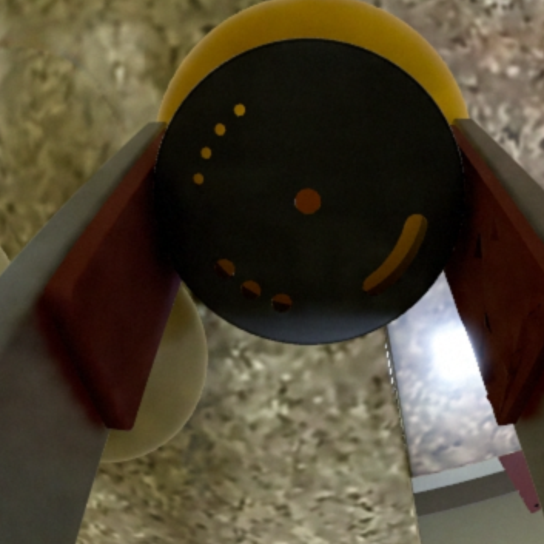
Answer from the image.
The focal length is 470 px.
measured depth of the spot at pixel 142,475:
9.1in
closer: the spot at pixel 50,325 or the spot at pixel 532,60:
the spot at pixel 50,325
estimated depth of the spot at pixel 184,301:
6.3in
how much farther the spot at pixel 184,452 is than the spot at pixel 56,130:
1.5in
